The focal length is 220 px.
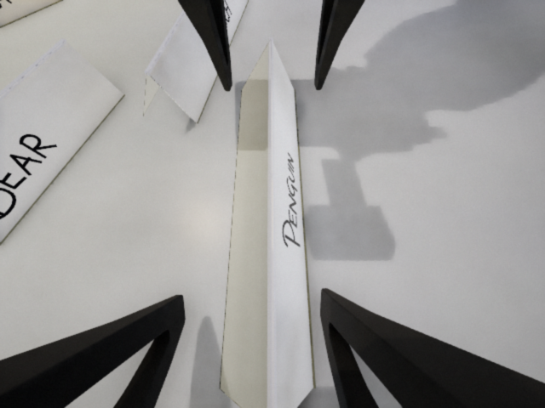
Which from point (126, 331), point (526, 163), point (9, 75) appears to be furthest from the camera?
point (9, 75)

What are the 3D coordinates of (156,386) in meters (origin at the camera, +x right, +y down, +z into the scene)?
(-0.041, 0.064, 0.076)

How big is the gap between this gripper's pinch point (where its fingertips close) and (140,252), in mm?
78

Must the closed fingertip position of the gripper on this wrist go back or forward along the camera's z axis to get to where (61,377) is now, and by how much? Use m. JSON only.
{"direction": "back", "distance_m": 0.056}

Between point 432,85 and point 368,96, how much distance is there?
0.057m

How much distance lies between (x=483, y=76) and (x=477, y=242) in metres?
0.157

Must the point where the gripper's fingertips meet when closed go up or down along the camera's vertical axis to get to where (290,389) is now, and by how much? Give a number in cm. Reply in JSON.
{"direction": "down", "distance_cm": 2.4}

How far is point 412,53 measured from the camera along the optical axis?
0.201 m

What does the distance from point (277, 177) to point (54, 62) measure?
17.2 cm

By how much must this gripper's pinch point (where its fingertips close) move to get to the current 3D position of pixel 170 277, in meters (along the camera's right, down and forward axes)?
(-0.048, -0.004, 0.024)

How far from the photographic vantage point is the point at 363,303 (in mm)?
117

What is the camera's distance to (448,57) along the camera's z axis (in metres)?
0.199

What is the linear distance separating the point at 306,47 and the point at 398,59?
0.085m

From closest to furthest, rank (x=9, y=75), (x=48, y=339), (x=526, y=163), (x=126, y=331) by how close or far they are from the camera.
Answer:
(x=126, y=331) → (x=48, y=339) → (x=526, y=163) → (x=9, y=75)

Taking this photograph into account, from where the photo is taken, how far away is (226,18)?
0.676 ft

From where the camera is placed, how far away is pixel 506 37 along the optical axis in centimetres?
21.0

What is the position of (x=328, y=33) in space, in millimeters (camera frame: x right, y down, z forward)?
(32, -97, 124)

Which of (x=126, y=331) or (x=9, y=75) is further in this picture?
(x=9, y=75)

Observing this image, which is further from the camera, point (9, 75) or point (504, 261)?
point (9, 75)

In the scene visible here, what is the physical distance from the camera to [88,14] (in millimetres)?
232

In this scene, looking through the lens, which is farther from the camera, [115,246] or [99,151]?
[99,151]

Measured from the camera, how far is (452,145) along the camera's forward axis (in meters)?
0.159

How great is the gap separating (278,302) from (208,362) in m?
0.056

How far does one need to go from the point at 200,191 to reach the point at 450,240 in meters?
0.158

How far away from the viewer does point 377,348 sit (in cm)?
4.9

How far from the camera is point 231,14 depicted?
0.212 metres

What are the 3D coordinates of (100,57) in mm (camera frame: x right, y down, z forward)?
(-161, -137, 203)
